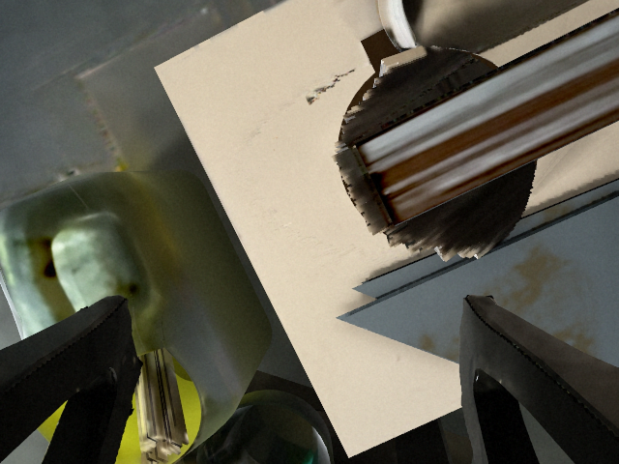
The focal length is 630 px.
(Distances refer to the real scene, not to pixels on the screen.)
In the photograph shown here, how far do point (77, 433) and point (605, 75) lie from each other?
0.753 feet

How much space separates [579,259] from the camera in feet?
1.085

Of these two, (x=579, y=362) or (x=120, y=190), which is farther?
(x=120, y=190)

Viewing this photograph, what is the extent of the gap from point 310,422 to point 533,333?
25.79 inches

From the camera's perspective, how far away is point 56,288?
1.747 feet

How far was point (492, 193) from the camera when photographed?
0.310 meters

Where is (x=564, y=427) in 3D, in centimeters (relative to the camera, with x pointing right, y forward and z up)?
(2.9, 7.1, -2.2)

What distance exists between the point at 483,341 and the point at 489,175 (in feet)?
0.540

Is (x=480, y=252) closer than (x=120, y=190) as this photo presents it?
Yes

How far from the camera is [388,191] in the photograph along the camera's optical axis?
257 mm

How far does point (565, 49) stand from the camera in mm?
244

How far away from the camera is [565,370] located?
2.99 inches

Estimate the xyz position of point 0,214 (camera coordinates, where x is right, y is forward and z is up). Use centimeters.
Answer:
(-25.8, 52.3, 1.5)

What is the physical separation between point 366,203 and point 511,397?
0.528 feet

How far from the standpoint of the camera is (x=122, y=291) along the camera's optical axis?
0.528m

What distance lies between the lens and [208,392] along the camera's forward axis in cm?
57.1

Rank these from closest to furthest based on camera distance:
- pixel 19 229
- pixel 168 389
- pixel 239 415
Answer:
pixel 19 229 → pixel 168 389 → pixel 239 415

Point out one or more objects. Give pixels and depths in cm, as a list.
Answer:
- grey metal sheet (381,287): 34.7 cm
